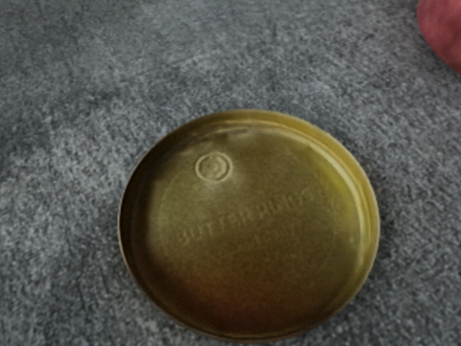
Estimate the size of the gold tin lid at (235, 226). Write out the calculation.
True size ~ 15.7 cm
Opposite edges: (118, 226), (379, 226)
Size in the image = 379 - 118 = 261 px
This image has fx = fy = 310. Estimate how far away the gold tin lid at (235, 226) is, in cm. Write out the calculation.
Depth = focal length * true size / size in the image = 310 * 15.7 / 261 = 18.6 cm
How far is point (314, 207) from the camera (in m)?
0.202
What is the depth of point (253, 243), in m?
0.192
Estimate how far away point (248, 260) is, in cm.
18.7
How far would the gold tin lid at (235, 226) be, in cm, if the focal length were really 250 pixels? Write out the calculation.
Depth = focal length * true size / size in the image = 250 * 15.7 / 261 = 15.0 cm
